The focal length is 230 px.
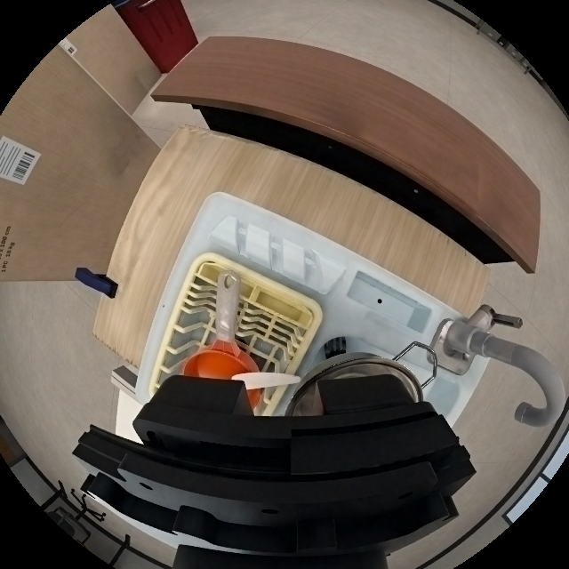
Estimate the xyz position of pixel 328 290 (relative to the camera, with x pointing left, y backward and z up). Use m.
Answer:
(-0.037, -0.192, -0.005)

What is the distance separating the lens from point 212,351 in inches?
8.36

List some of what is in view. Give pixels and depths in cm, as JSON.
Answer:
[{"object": "orange red pan", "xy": [220, 360], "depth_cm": 24.3}, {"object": "toy knife", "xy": [256, 379], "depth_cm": 20.4}, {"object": "grey faucet", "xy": [510, 353], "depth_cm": 10.6}, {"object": "yellow dish rack", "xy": [282, 301], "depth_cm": 23.8}]

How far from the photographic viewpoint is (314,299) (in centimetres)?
20.5

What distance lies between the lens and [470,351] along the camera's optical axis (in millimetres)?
158

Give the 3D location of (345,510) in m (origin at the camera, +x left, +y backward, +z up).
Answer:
(-0.009, -0.021, -0.033)

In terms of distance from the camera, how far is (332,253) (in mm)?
204

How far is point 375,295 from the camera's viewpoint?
0.789ft

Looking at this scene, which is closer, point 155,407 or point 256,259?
point 155,407

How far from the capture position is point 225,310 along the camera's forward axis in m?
0.20

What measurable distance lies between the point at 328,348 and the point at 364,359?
14.2 cm

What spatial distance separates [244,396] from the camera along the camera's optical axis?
0.05 metres

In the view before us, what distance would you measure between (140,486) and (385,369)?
17.1cm

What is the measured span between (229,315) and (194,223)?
9.7 cm

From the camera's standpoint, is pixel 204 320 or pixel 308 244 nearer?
pixel 308 244

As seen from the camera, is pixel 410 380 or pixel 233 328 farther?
pixel 233 328

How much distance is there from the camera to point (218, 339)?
0.21m

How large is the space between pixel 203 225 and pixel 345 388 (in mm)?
205
